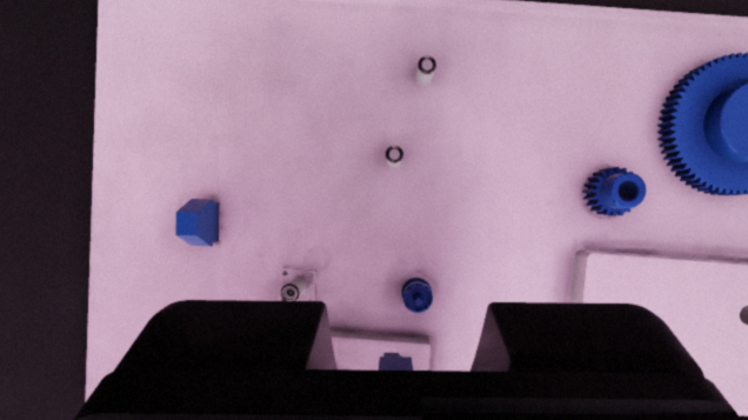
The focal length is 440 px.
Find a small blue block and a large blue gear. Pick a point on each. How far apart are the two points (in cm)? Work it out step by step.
Small blue block: pixel (202, 231), depth ≈ 19.1 cm
Large blue gear: pixel (726, 128), depth ≈ 18.6 cm
Gap across the image ≈ 22.6 cm
Depth gap = 19.1 - 18.6 = 0.5 cm
Total distance = √(gap across the image² + depth gap²) = √(22.6² + 0.5²) = 22.6 cm
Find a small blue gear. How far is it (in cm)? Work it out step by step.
Location: (607, 182)
Edges: (613, 167), (613, 216)
Apparent size = 216 - 167 = 49 px
Physical size ≈ 2.2 cm
Distance from the camera = focal length × physical size / apparent size = 440 × 2.2 / 49 = 19.8 cm
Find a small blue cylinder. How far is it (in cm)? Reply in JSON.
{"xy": [411, 294], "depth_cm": 19.9}
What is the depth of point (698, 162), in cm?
19.7
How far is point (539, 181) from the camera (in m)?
0.209
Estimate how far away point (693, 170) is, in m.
0.198
